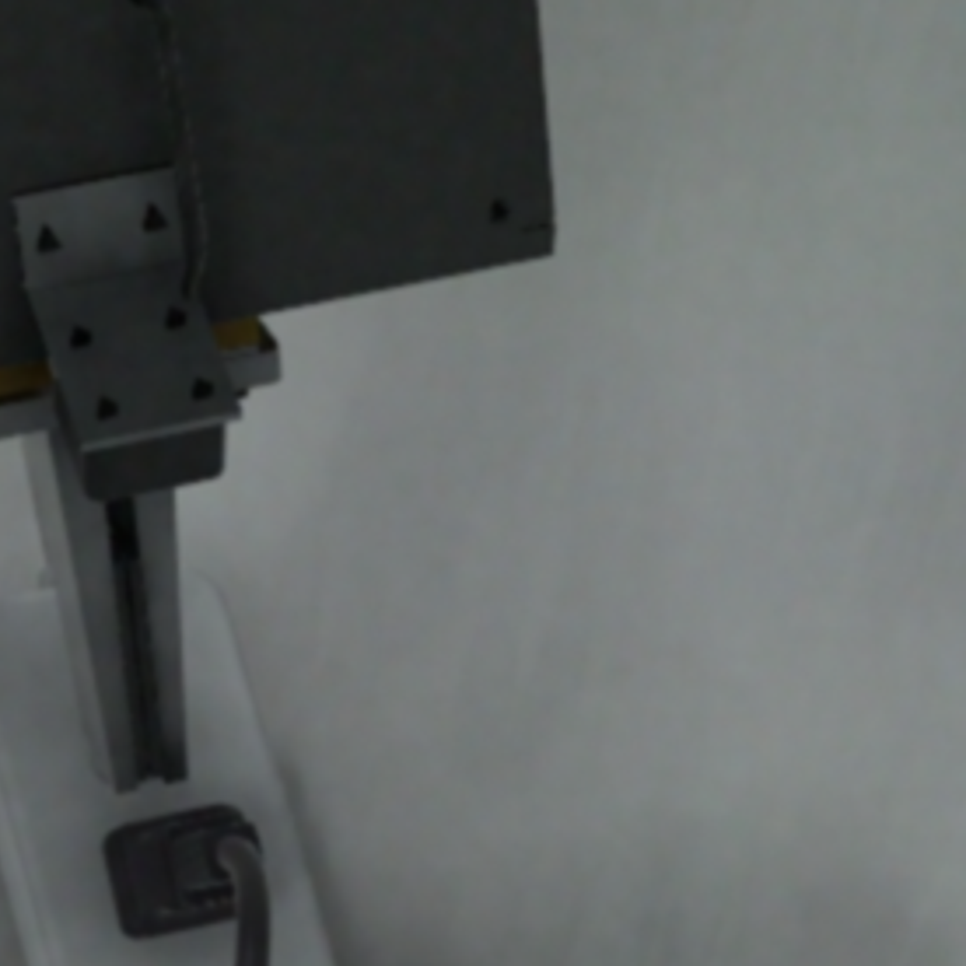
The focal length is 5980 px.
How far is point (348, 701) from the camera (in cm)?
110.8
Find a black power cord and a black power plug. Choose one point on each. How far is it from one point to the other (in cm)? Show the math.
Black power cord: at (250, 866), depth ≈ 99.8 cm
Black power plug: at (152, 901), depth ≈ 103.7 cm
Difference across the image ≈ 1.9 cm
Depth difference = 103.7 - 99.8 = 3.9 cm
Straight-line distance = √(difference across the image² + depth difference²) = √(1.9² + 3.9²) = 4.3 cm
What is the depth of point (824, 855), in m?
1.106
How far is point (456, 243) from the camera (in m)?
1.000
